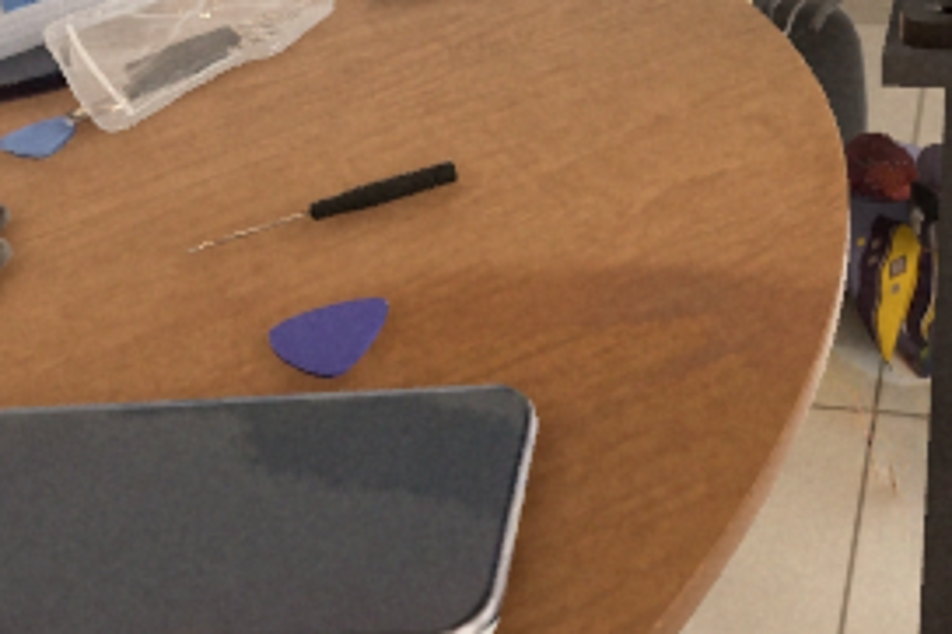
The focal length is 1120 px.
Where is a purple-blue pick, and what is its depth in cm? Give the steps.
Position in the image: (309, 352)
Edges: (277, 354), (380, 328)
Size in the image = √((380 − 277)² + (354 − 328)²) = 106 px
Physical size ≈ 2.7 cm
Distance from the camera = focal length × physical size ÷ size in the image = 1120 × 2.7 ÷ 106 = 28.5 cm
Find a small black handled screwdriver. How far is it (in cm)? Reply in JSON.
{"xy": [355, 201], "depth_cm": 34.5}
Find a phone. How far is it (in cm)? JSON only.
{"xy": [75, 509], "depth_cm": 24.6}
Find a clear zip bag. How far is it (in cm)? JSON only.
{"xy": [271, 12], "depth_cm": 46.4}
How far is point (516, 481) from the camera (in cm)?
23.8
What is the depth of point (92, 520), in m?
0.24
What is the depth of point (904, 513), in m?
1.21
